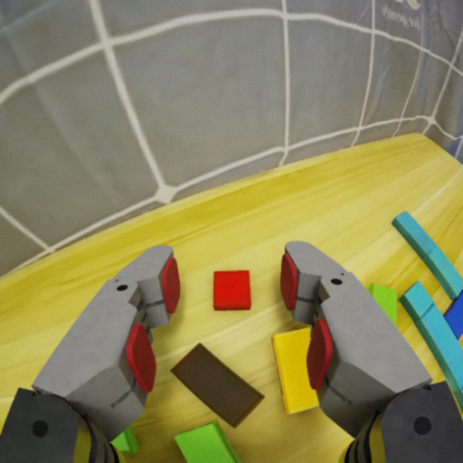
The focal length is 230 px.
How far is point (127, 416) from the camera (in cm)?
6.2
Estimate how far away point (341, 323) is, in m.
0.07
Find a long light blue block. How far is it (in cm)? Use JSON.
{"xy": [449, 344], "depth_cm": 11.8}
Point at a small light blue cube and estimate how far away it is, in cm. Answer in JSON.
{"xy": [417, 304], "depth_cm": 14.8}
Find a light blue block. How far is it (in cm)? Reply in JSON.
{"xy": [421, 240], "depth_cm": 19.1}
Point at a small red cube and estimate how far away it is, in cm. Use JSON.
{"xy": [227, 289], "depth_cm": 17.0}
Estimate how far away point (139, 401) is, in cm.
6.9
